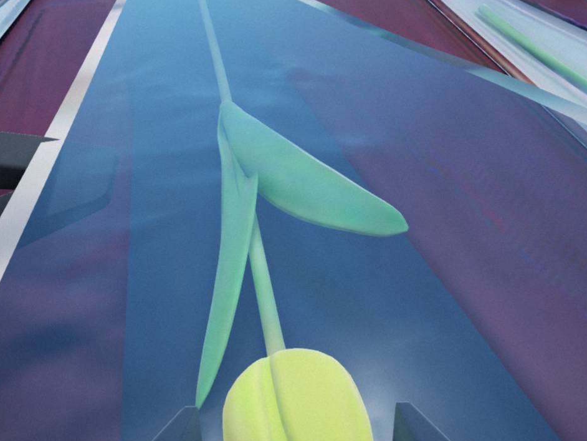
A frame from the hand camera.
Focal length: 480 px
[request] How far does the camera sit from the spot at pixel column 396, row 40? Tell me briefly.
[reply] Approximately 13 cm.
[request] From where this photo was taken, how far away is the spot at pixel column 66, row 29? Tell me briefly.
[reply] 28 cm or so.
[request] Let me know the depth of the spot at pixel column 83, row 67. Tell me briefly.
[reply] Its depth is about 14 cm.
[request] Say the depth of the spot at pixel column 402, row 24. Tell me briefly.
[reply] 28 cm from the camera.
